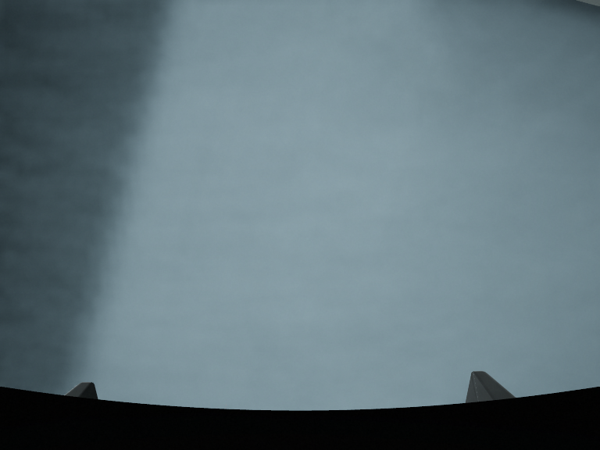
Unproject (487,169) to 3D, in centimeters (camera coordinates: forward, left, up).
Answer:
(99.2, -31.9, 9.4)

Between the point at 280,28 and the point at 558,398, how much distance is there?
40.92 inches

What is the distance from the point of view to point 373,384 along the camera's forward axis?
0.993 metres

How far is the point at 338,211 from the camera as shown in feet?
3.264

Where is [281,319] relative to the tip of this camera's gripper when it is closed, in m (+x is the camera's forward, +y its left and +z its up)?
(0.854, 0.027, -0.121)

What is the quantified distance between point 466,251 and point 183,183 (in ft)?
1.627

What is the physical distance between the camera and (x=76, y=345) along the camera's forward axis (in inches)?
39.35

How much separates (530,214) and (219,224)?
528 mm

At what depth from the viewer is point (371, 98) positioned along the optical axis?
99.5 centimetres

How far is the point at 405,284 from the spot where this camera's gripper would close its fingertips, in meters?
0.873

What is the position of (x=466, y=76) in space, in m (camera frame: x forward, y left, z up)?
(0.993, -0.284, 0.253)

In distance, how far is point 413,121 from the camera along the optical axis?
994 millimetres

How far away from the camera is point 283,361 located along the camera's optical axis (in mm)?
995

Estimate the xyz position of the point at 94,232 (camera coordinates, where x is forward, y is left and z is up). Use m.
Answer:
(1.000, 0.351, -0.013)

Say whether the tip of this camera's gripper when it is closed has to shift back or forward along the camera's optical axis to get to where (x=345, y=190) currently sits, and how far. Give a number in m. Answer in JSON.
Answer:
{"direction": "forward", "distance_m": 0.854}

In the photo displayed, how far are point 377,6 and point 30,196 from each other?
67.7cm

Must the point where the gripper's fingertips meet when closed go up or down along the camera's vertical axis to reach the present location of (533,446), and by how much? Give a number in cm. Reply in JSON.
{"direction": "up", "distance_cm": 3.3}

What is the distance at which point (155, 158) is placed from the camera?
999 millimetres

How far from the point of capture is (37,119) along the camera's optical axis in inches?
39.46

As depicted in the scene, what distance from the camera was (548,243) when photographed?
99.0 cm

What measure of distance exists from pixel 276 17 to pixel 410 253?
1.519 ft

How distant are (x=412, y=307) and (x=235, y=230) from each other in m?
0.329
